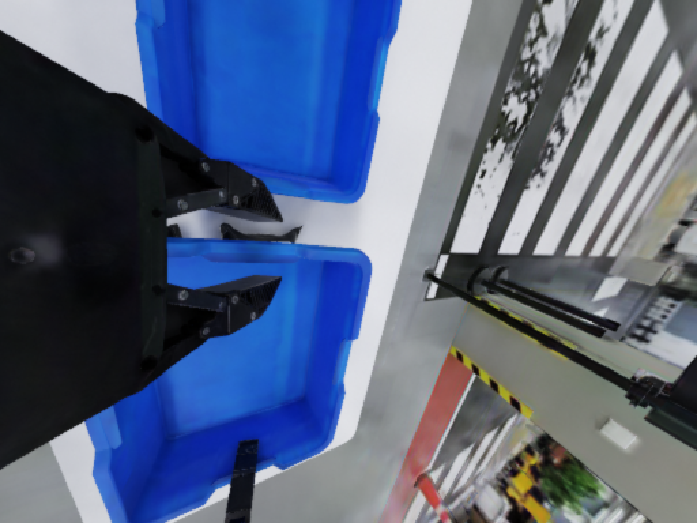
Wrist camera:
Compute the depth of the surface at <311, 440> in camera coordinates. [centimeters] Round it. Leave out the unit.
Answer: 32
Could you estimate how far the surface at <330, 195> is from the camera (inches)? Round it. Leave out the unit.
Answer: 11
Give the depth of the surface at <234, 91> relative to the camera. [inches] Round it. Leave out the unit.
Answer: 10
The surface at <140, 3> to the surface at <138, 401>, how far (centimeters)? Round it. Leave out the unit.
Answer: 36
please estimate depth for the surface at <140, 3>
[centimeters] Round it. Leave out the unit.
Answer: 17
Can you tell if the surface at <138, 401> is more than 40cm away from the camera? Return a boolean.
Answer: False
